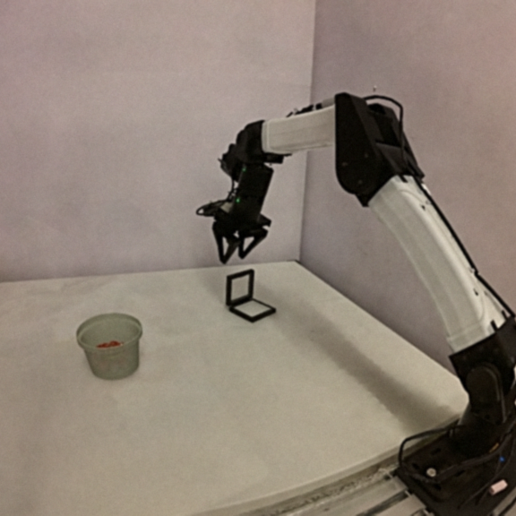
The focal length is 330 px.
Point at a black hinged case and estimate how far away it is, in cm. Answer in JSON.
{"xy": [240, 308], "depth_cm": 67.0}
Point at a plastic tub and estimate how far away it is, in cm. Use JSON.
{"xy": [90, 331], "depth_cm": 45.5}
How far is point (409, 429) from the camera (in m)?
0.369
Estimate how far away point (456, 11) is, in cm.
43.1
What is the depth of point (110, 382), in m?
0.420
